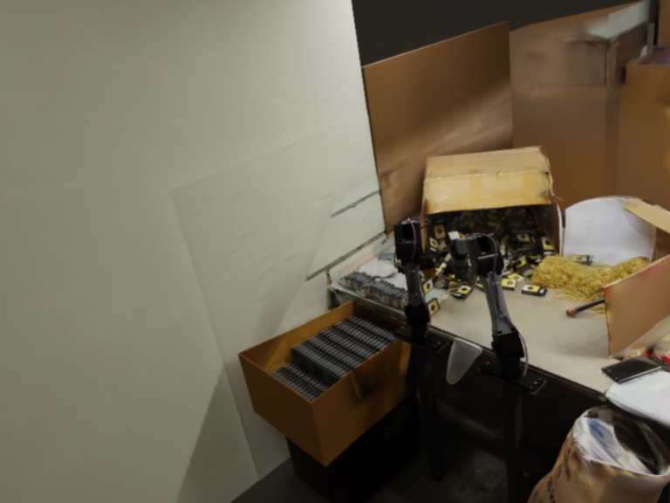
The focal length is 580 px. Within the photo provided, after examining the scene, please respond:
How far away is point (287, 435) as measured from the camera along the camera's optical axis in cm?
224.1

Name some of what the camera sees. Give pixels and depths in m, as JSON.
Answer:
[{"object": "big carton", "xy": [461, 191], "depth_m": 2.511}, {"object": "packed carton", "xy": [338, 389], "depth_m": 2.045}]

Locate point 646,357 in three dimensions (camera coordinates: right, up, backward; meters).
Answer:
(0.994, -0.339, -1.845)

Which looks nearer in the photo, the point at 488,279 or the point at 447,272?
the point at 488,279

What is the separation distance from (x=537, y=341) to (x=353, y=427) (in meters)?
0.741

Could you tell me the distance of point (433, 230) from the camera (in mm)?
2759

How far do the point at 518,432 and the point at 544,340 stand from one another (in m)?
0.334

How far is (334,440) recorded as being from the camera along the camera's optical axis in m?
2.097

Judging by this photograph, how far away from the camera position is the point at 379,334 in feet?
7.888

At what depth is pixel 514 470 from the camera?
203.3 centimetres

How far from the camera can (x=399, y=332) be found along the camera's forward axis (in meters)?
2.189

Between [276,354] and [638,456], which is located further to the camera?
[276,354]

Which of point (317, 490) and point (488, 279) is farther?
point (317, 490)

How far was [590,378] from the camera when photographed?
183.1 cm

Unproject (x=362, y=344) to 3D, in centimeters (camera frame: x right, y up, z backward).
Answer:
(11.2, -37.9, -235.5)

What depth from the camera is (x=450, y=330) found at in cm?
219.0

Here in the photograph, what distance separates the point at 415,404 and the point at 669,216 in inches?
49.00

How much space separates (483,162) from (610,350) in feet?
3.558
